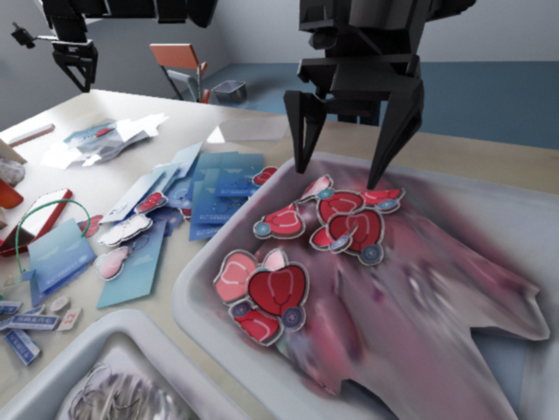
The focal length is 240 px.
Is distance camera to the blue card at (200, 172) smaller than 20 centimetres?
Answer: No.
Say whether the chair at (169, 53) is located less than 70 centimetres from the camera that shot this.
Answer: No.
How far away from the viewer does pixel (467, 164) sit (cm)? A rough figure will do. Don't use digits.
Answer: Thirty-six centimetres.
